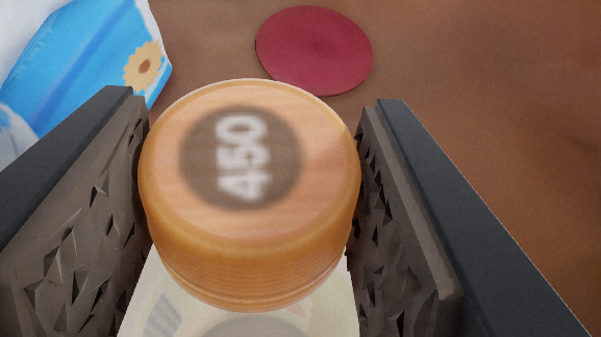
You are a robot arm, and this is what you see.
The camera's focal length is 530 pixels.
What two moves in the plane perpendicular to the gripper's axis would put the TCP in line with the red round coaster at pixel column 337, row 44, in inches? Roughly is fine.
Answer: 2 inches right, 2 inches down
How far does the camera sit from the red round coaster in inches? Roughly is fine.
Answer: ~16 inches
